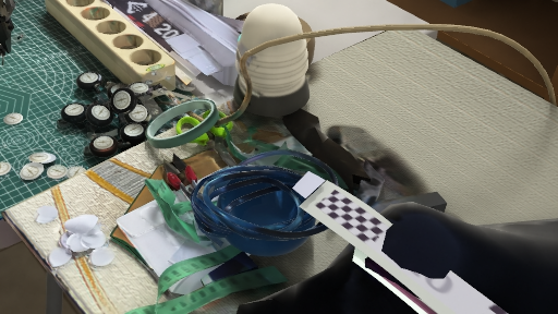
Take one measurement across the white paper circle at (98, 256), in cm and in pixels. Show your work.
True span ~ 2.2 cm
Endpoints: (90, 256), (114, 256)
Span in the image = 114 - 90 = 24 px
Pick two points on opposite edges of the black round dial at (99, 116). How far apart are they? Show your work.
True span ~ 3.2 cm
Endpoints: (87, 119), (113, 113)
Span in the image = sqrt((113 - 87)**2 + (119 - 113)**2) = 27 px
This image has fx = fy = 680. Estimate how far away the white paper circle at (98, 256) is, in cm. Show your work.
Depth = focal length * true span / span in the image = 680 * 2.2 / 24 = 62.3 cm
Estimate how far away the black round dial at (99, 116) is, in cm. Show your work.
Depth = focal length * true span / span in the image = 680 * 3.2 / 27 = 80.6 cm
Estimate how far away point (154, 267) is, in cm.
63.0
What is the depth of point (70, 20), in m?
0.947
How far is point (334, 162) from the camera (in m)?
0.738
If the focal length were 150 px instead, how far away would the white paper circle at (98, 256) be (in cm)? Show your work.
Depth = focal length * true span / span in the image = 150 * 2.2 / 24 = 13.8 cm
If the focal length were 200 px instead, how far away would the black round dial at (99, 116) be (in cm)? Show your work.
Depth = focal length * true span / span in the image = 200 * 3.2 / 27 = 23.7 cm
